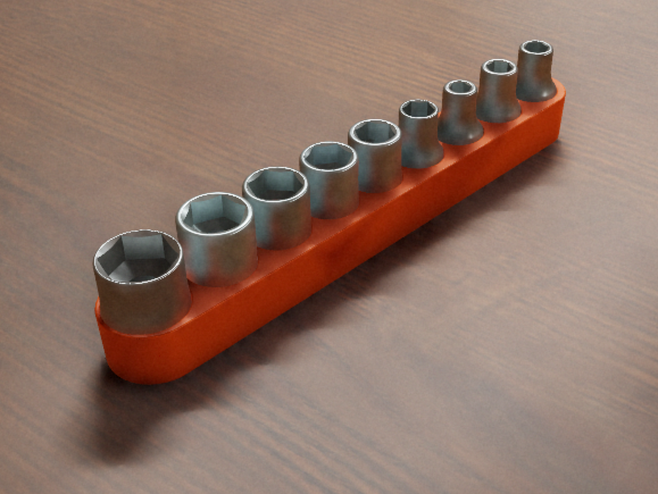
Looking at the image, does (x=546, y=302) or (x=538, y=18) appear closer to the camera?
(x=546, y=302)

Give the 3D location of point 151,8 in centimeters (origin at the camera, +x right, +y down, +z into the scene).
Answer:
(-5.2, -7.0, 29.9)

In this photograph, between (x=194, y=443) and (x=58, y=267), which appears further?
(x=58, y=267)

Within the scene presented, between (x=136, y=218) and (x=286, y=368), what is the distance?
57mm

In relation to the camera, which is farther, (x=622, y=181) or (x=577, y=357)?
(x=622, y=181)

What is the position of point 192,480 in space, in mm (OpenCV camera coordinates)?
(-22, 37, 162)

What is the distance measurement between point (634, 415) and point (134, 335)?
85mm

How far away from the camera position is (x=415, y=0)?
0.30m

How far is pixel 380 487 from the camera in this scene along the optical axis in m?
0.16

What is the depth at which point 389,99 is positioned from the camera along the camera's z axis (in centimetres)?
25.5

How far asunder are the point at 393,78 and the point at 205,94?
1.92 inches

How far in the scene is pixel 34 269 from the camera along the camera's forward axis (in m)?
0.20

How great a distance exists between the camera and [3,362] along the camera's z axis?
0.602 ft

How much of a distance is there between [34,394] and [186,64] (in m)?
0.12

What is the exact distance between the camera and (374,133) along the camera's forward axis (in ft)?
0.67

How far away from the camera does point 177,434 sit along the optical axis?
16.9 cm

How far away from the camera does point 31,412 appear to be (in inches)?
6.85
